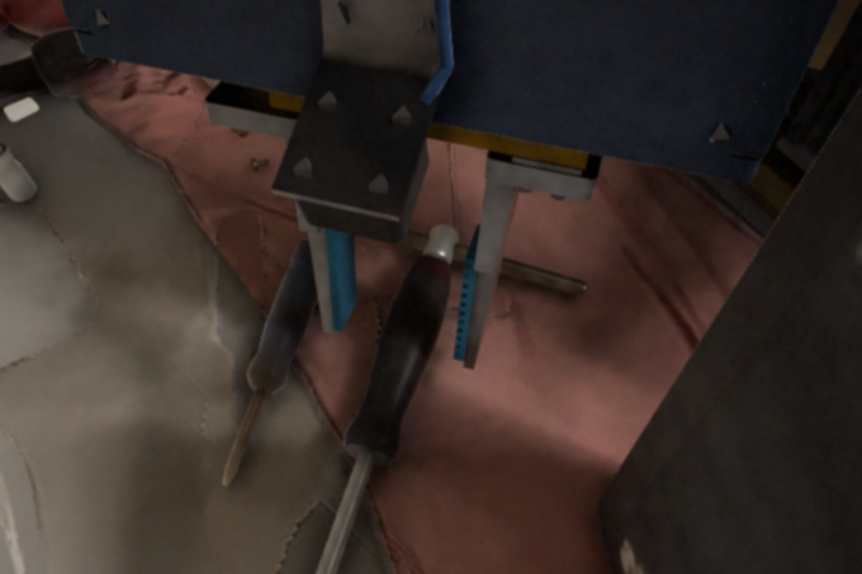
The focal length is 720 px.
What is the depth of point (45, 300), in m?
0.290
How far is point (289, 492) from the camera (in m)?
0.247
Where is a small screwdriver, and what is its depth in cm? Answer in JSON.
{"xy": [282, 338], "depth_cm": 26.2}
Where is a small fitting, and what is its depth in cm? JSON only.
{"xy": [3, 164], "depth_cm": 30.0}
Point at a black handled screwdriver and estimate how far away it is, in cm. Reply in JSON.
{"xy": [397, 380], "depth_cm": 24.3}
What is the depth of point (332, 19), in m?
0.145
